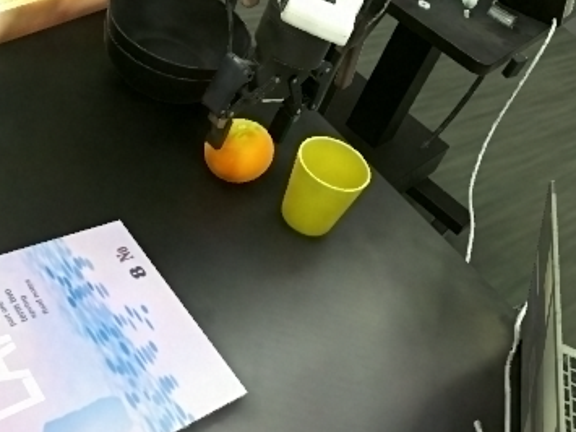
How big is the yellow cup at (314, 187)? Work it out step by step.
True size ≈ 10.3 cm
Endpoints: (286, 222), (349, 146)
Size in pixels = √((349 - 286)² + (222 - 146)²) = 99 px
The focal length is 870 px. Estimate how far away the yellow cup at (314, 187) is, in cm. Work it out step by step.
Distance from the camera = focal length · true size / size in pixels = 870 · 10.3 / 99 = 90.5 cm
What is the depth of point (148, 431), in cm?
66.4
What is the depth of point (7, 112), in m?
0.888
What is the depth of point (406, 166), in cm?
200.2
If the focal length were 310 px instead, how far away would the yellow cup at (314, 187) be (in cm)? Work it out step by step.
Distance from the camera = focal length · true size / size in pixels = 310 · 10.3 / 99 = 32.3 cm
